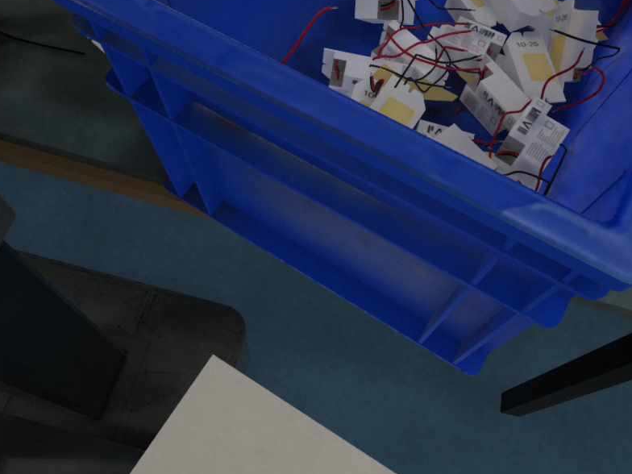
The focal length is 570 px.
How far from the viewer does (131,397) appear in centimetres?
97.7

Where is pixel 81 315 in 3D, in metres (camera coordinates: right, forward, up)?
(-0.320, 0.787, -0.107)

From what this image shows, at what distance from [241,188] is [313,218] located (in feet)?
0.212

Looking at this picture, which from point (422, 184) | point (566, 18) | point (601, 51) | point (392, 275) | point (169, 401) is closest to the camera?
point (422, 184)

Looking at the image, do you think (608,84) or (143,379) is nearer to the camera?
(608,84)

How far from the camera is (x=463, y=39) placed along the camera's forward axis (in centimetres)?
53.1

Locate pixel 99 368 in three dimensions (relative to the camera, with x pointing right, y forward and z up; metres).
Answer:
(-0.338, 0.901, -0.207)

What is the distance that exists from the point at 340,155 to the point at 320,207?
100 millimetres

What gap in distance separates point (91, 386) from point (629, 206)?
84.1 centimetres

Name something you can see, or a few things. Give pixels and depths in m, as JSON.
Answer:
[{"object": "white driver", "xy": [567, 39], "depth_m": 0.504}]

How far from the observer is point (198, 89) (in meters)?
0.286

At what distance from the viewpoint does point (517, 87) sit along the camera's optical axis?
495 millimetres

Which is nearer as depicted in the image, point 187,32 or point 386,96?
point 187,32

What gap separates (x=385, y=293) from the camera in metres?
0.437

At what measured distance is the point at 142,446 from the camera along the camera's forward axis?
945 millimetres

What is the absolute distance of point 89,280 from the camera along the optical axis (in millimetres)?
1061

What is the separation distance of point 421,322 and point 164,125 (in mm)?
236

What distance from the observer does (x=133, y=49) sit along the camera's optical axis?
0.294 m
